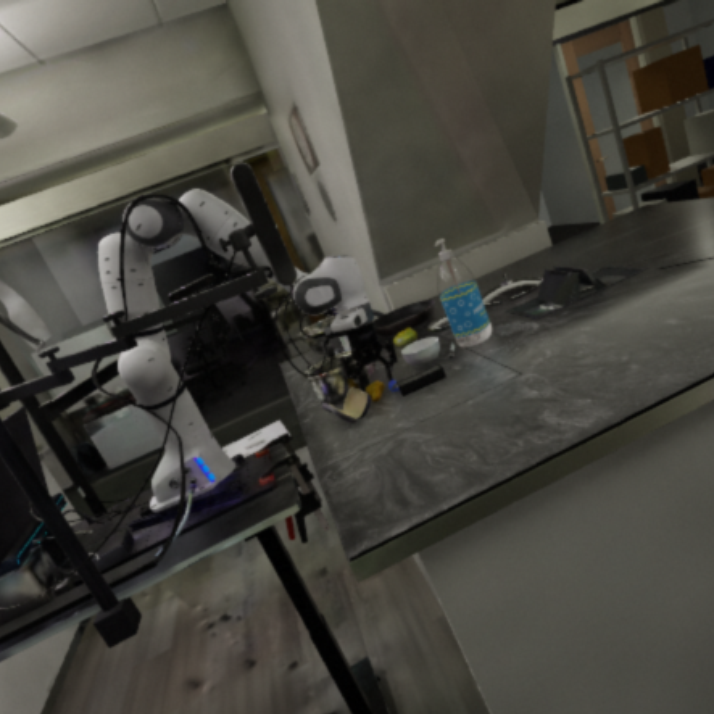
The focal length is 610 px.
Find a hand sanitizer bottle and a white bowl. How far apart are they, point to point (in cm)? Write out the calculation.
Hand sanitizer bottle: at (466, 318), depth ≈ 167.7 cm
White bowl: at (427, 353), depth ≈ 169.0 cm
Difference in the image plane ≈ 14.4 cm
Depth difference = 169.0 - 167.7 = 1.3 cm
Total distance = √(difference in the image plane² + depth difference²) = √(14.4² + 1.3²) = 14.5 cm
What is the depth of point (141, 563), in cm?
131.9
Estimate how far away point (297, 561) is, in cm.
312.5
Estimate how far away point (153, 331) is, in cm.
146.4
